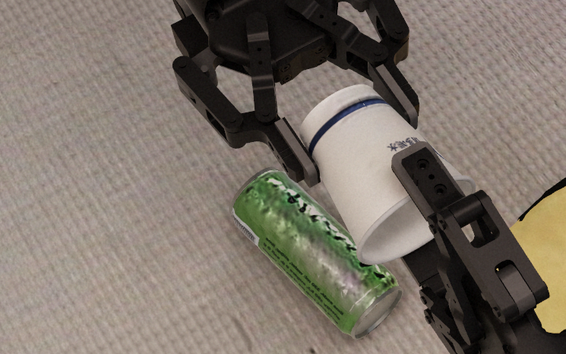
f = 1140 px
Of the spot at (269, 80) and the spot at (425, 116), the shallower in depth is the spot at (269, 80).
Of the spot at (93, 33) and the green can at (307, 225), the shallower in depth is the green can at (307, 225).
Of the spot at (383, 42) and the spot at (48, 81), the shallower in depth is the spot at (383, 42).
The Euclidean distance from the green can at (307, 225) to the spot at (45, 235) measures 0.224m.
